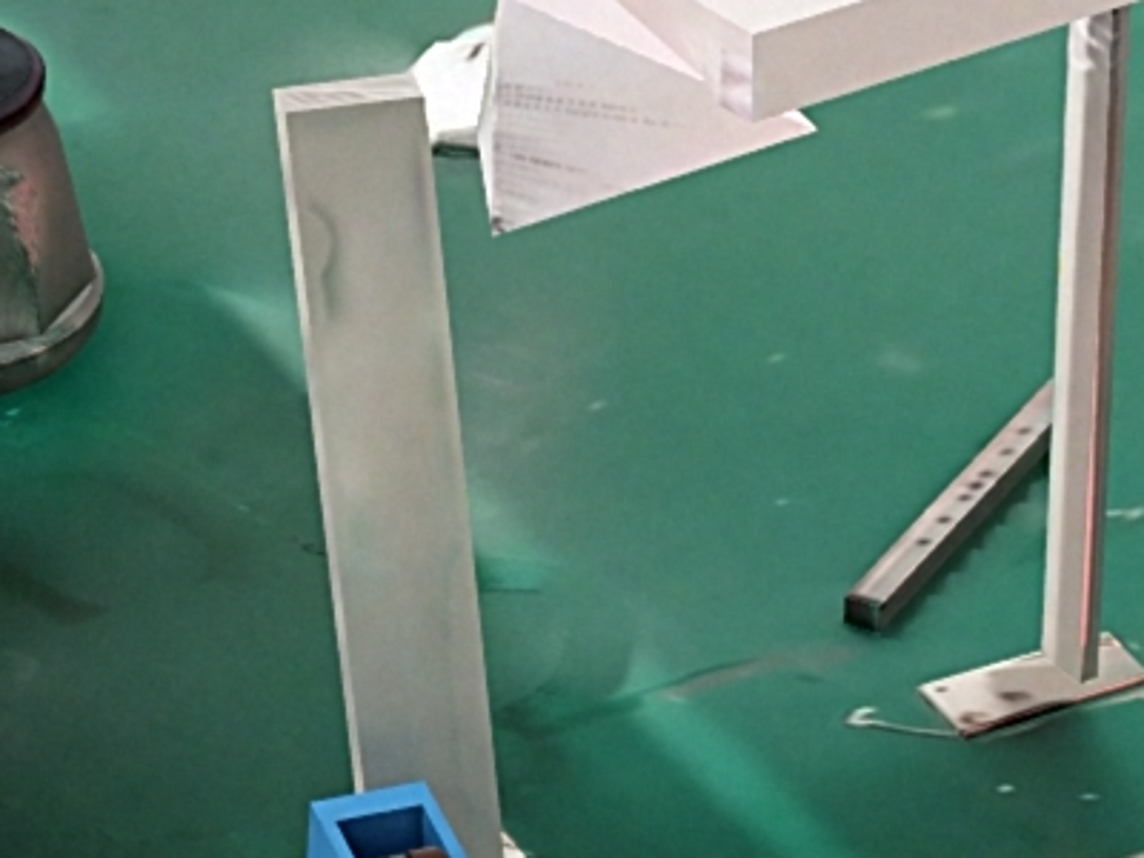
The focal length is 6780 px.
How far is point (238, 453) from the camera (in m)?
3.159
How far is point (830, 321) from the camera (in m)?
3.290
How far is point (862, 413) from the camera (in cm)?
322.1
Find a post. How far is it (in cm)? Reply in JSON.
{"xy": [421, 636], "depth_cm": 281.2}
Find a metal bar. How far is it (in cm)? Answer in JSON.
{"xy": [908, 567], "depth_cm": 308.4}
